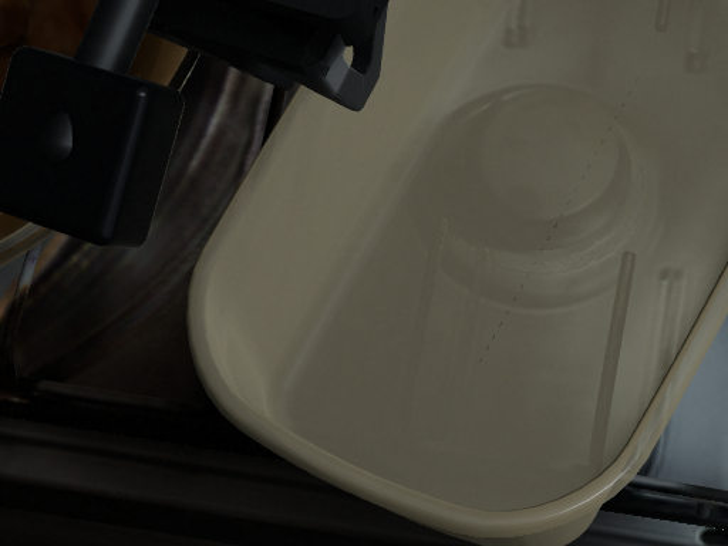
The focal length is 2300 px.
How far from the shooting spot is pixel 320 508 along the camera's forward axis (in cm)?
73.8

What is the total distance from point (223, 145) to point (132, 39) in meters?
0.24

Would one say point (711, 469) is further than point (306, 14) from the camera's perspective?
Yes

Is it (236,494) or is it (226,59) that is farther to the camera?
(236,494)

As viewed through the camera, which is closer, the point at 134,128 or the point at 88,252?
the point at 134,128

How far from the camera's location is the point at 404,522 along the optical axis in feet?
2.41

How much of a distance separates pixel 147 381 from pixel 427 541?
0.373 feet

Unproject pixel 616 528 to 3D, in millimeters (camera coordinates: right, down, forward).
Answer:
(80, 81, 729)

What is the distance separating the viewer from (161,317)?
30.91 inches

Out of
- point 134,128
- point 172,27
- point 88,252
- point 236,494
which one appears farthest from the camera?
point 88,252

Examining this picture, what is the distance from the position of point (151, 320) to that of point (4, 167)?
0.710 feet

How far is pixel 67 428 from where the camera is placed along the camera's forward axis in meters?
0.76

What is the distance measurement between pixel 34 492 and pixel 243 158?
142 mm

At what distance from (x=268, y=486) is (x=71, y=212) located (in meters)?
0.20

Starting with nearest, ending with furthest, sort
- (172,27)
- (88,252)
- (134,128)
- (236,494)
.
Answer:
(134,128), (172,27), (236,494), (88,252)

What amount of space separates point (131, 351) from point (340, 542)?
101 millimetres

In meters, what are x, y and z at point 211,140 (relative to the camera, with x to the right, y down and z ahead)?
(-0.054, -0.047, 0.816)

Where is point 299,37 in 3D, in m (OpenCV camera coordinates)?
(-0.017, -0.061, 0.600)

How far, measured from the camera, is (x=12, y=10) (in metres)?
0.76

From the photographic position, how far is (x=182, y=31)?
0.63m

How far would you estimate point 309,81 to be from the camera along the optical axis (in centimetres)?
62.8

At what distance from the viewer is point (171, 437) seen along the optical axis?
2.507ft

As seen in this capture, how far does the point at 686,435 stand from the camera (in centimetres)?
75.4
